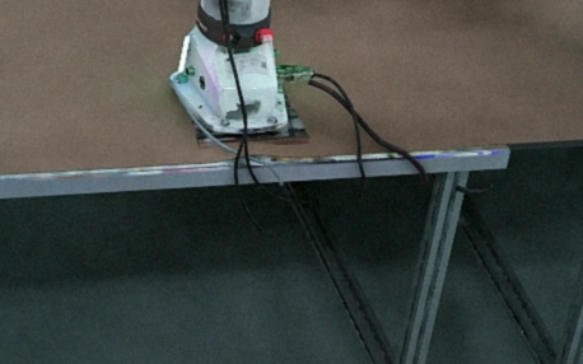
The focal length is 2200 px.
- Next, the distance between the point at (77, 206) and the point at (110, 228).
[1] 0.2 metres [2] 0.1 metres
- [2]
- I'd like the distance from the camera to the point at (110, 228).
[1] 9.8 metres [2] 21.3 metres [3] 4.5 metres
- [3]
- Order the point at (77, 206) and the point at (83, 93) by distance to the camera: which is closest?
[1] the point at (83, 93) [2] the point at (77, 206)
- [1]
- Which of the point at (130, 166) and the point at (395, 325) is the camera farther from?
[1] the point at (395, 325) [2] the point at (130, 166)
- [1]
- Estimate how far the point at (400, 57) lies from the point at (130, 166) in the physical scene.
[1] 0.6 metres [2] 0.4 metres [3] 0.3 metres [4] 0.2 metres
- [1]
- Depth reading at the point at (400, 57)?
[1] 1.4 metres [2] 3.8 metres [3] 6.1 metres [4] 2.3 metres
- [2]
- How far does the camera sit from the point at (63, 157)?
[1] 7.3 metres [2] 15.9 metres [3] 3.4 metres
- [3]
- Work out how far the point at (63, 157) is from the point at (395, 325).
[1] 0.7 metres [2] 1.2 metres
- [2]
